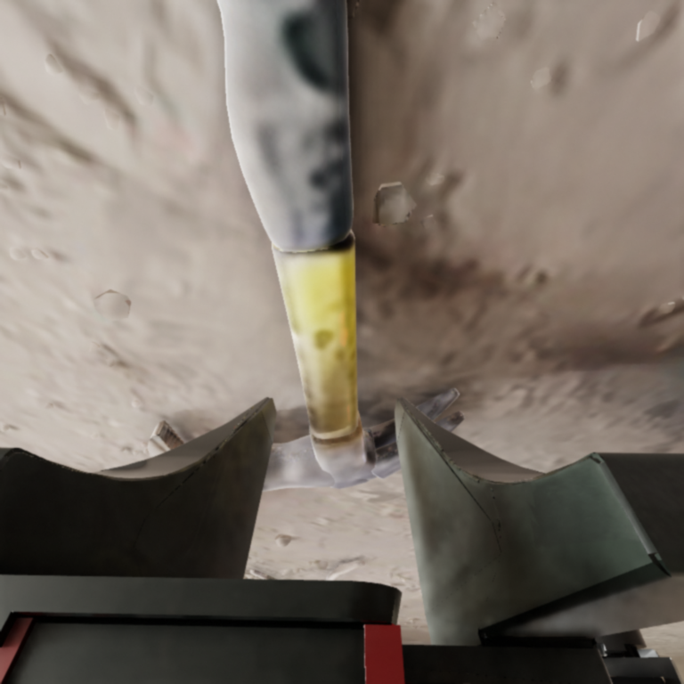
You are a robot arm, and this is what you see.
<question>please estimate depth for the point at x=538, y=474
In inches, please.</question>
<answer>2.7 inches or so.</answer>
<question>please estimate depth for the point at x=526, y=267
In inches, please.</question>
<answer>4.4 inches or so.</answer>
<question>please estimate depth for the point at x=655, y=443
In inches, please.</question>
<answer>7.4 inches or so.</answer>
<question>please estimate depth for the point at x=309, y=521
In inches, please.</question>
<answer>11.7 inches or so.</answer>
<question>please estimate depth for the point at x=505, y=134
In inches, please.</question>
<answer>3.4 inches or so.</answer>
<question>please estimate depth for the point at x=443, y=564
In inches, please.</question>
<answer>3.4 inches or so.</answer>
